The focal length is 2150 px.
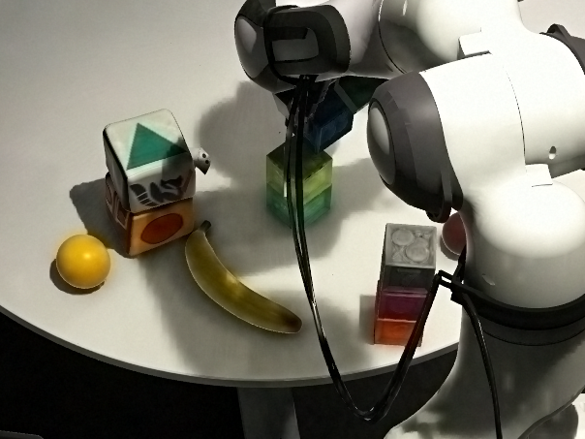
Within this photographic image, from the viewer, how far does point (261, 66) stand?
2064 millimetres

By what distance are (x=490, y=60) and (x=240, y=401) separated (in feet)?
5.022

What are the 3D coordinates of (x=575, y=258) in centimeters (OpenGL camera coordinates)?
(22.1, -3.0, -169.5)

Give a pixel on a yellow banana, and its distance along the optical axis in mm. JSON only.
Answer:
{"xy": [199, 243], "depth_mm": 2447}

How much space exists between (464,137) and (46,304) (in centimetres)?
86.1

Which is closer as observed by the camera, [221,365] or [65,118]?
[221,365]

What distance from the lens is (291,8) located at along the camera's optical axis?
2.023 metres

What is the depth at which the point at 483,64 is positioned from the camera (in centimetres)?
172.3

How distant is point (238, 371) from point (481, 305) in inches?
27.91

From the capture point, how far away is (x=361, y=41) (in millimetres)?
1890

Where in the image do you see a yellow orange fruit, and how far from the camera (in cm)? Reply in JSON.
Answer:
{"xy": [76, 266], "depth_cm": 240.8}

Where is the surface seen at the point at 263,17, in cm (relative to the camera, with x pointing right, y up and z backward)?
(-2.7, 19.1, -203.8)

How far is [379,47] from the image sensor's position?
1869mm

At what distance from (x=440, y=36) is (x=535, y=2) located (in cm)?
96.3

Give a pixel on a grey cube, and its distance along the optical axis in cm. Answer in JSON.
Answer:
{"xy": [402, 241], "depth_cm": 230.1}

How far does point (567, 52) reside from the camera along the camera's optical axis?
1.741 meters

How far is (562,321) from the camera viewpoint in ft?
5.619

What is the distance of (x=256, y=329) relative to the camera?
2.423 m

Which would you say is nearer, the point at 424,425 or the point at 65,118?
the point at 424,425

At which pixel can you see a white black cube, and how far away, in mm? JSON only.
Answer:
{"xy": [154, 141], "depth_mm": 2369}

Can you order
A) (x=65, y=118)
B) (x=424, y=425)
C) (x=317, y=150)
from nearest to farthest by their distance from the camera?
(x=424, y=425)
(x=317, y=150)
(x=65, y=118)
